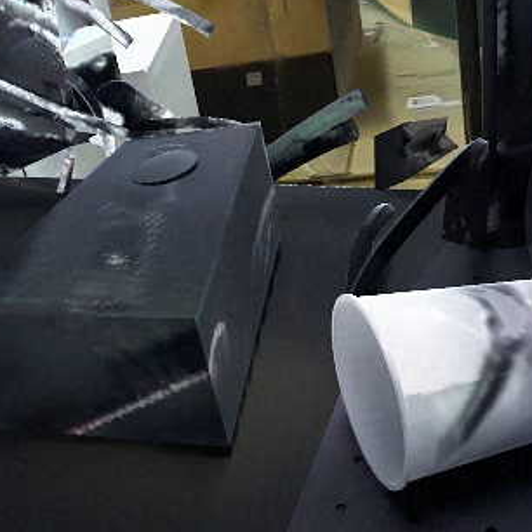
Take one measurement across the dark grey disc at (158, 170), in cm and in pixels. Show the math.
Real span ≈ 3.9 cm
Opposite edges: (132, 179), (198, 157)
Apparent span = √((198 - 132)² + (179 - 157)²) = 70 px
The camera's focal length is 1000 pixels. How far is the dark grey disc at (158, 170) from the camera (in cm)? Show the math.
Distance = focal length · real span / apparent span = 1000 · 3.9 / 70 = 55.7 cm
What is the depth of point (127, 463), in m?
0.481
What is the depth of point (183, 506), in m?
0.449
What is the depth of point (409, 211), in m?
0.486
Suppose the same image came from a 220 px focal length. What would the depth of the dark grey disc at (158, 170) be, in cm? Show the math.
Distance = focal length · real span / apparent span = 220 · 3.9 / 70 = 12.3 cm
